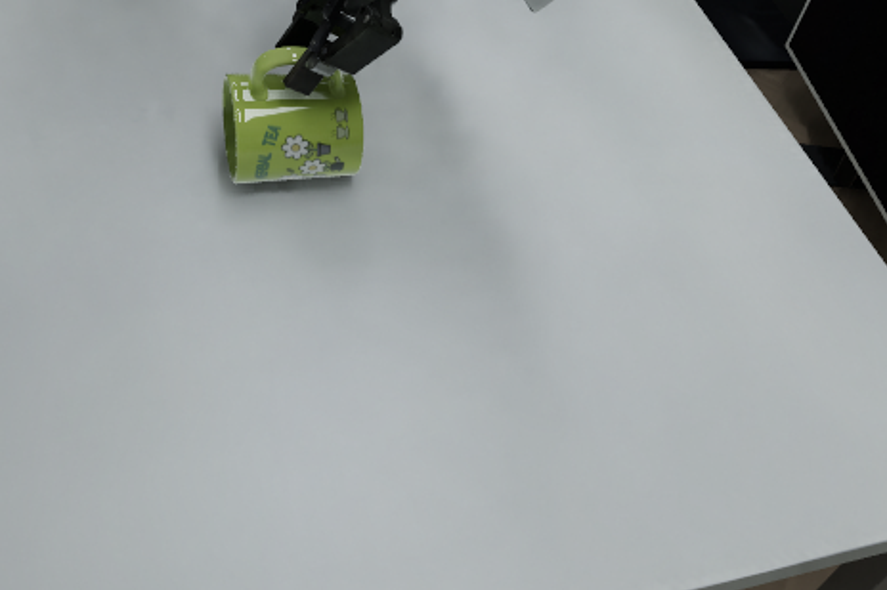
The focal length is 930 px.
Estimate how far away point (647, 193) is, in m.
0.85
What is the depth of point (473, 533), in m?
0.58
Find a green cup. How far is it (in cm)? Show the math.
Position in the image: (266, 144)
Edge pixels: (287, 45), (297, 179)
Apparent size = √((297 − 287)² + (179 − 45)²) = 134 px
Physical size ≈ 10.7 cm
Distance from the camera = focal length × physical size / apparent size = 930 × 10.7 / 134 = 74.3 cm
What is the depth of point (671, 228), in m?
0.83
